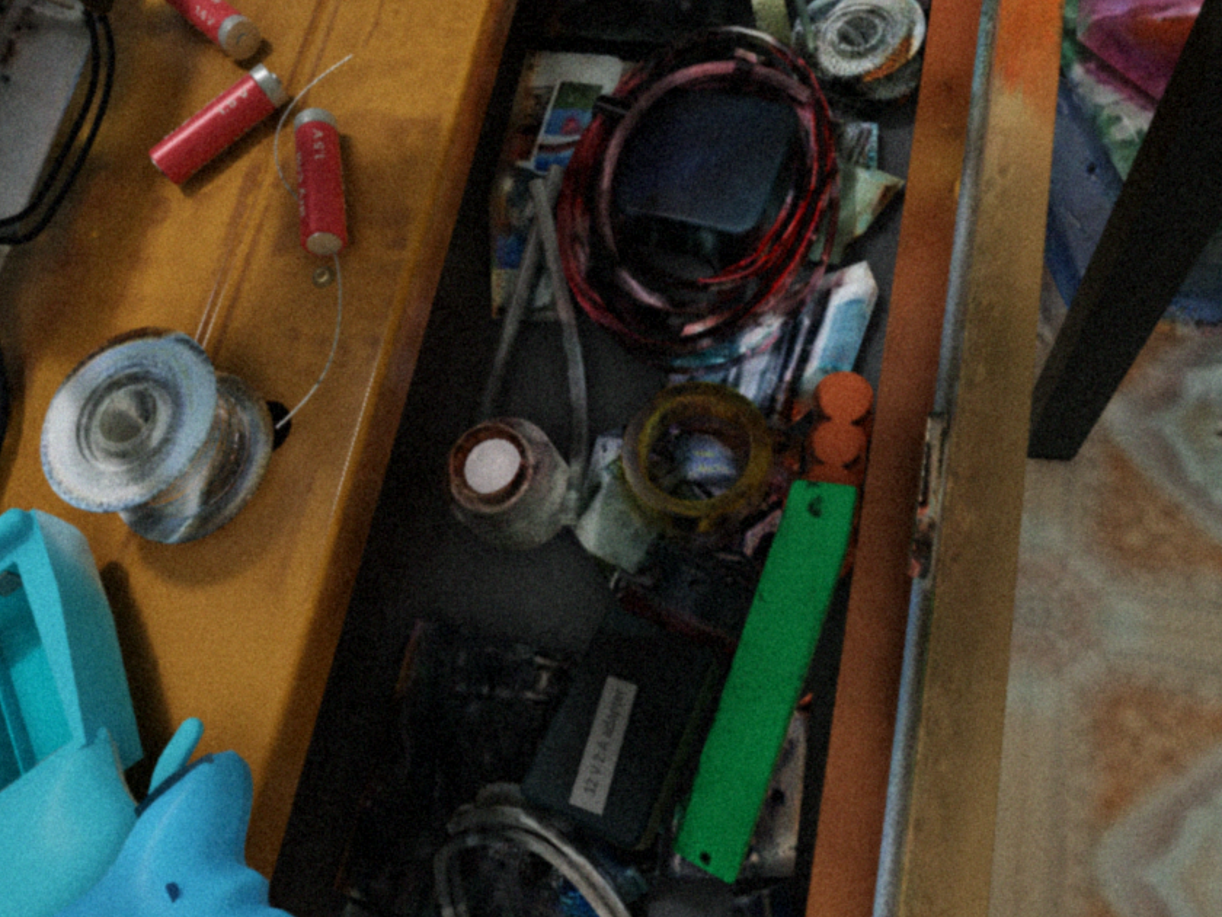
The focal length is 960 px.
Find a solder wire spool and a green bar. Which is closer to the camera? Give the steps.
Solder wire spool: pixel (124, 402), depth ≈ 27.2 cm
Green bar: pixel (767, 664), depth ≈ 31.8 cm
Compare the depths: 27.2 < 31.8
Closer: solder wire spool
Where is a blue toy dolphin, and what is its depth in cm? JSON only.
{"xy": [6, 601], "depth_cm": 26.5}
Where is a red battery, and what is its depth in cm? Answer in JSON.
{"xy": [312, 131], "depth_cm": 30.9}
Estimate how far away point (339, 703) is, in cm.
39.4
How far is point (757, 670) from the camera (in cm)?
31.9
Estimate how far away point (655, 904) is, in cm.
33.3
